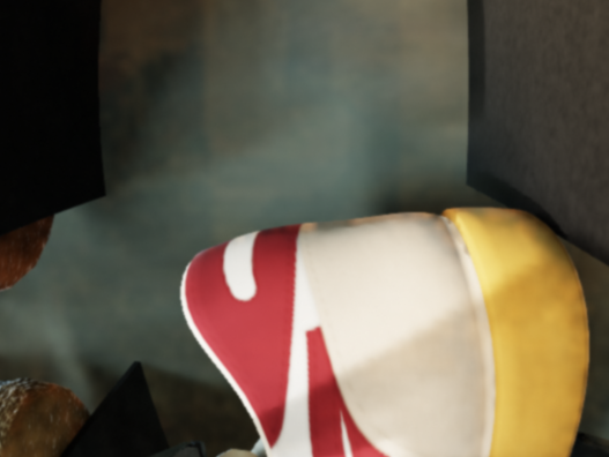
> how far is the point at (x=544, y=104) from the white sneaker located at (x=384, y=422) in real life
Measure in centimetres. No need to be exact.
~8 centimetres.
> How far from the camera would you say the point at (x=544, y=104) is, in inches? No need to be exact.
~3 inches.
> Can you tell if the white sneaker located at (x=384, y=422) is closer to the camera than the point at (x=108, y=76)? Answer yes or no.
Yes.
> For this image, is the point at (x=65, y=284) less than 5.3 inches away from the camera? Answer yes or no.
No.
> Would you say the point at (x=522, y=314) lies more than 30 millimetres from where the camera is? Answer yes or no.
Yes.
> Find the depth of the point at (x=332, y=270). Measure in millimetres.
~74 millimetres.
